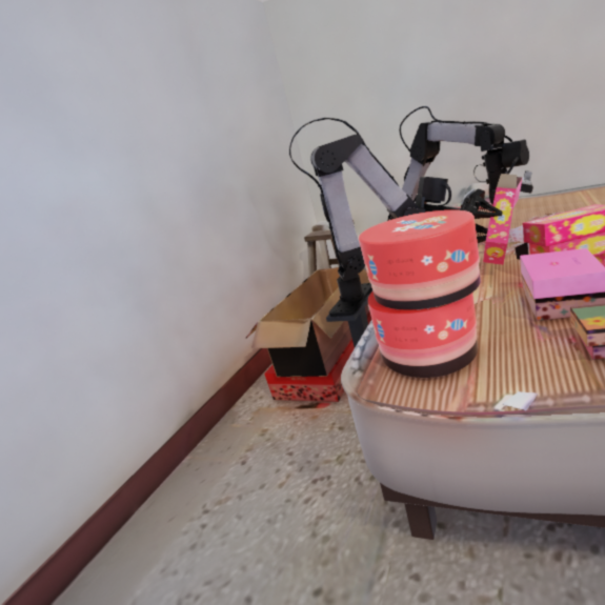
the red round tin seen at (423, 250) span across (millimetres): 188
